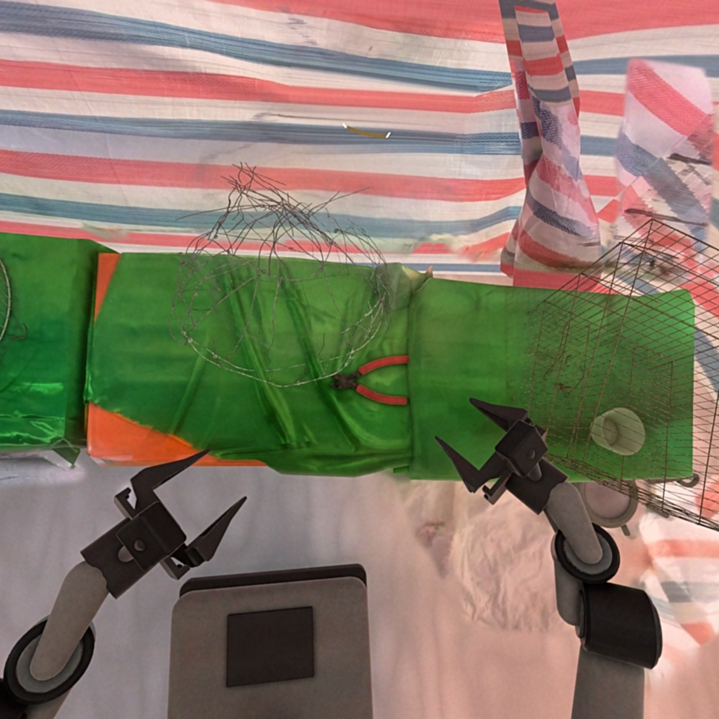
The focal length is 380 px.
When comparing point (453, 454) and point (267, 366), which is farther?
point (267, 366)

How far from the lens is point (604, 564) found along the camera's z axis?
14.68 inches

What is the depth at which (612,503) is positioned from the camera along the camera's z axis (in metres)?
1.19

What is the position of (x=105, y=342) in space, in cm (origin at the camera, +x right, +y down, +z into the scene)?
(-53.3, -3.6, 80.5)

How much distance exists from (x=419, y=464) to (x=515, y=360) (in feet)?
1.01

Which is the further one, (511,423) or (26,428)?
(26,428)

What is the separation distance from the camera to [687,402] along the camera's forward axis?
861mm

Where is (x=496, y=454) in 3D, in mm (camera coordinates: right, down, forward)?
(161, 111, 449)

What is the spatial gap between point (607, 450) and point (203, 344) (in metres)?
0.90

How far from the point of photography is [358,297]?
2.898 ft

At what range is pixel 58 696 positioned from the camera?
30.5 centimetres

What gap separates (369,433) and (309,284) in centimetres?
36.2

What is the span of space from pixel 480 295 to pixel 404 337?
19.3 cm

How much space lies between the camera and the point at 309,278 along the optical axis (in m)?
0.88

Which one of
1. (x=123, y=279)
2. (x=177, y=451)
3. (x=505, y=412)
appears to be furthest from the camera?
(x=123, y=279)

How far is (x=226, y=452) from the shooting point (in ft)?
2.58

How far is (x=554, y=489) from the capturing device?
416 millimetres
